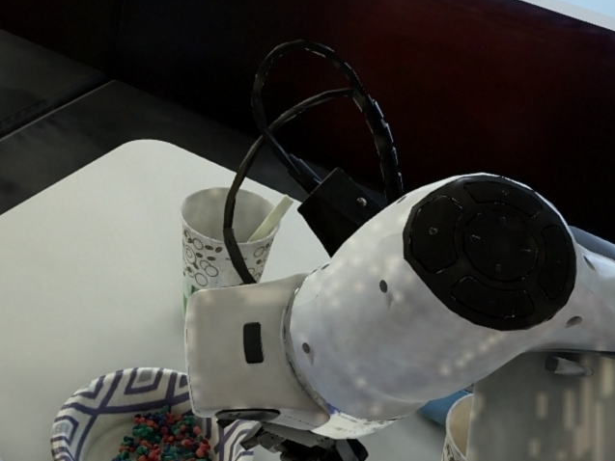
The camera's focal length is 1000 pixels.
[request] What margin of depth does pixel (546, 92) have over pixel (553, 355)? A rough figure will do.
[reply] Around 101 cm.
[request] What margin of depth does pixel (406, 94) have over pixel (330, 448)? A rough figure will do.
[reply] Around 93 cm.
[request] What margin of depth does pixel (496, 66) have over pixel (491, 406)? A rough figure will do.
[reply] Around 102 cm.
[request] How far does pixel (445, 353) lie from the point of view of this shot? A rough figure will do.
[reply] Around 41 cm.
